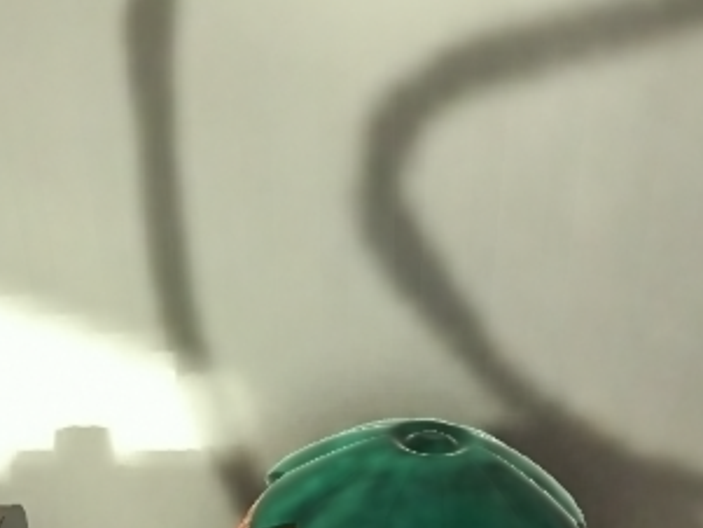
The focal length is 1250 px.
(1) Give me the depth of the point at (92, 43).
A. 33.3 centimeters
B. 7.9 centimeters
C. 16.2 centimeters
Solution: C
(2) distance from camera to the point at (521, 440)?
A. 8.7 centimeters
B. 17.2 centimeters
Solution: B
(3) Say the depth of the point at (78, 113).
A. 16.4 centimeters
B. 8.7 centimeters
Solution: A
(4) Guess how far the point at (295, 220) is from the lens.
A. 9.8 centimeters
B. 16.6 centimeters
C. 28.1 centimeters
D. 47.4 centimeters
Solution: B
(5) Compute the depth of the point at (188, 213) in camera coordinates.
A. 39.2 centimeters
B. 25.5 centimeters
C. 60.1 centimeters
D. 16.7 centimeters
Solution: D
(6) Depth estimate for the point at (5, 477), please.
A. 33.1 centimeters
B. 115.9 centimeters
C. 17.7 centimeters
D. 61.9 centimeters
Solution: C
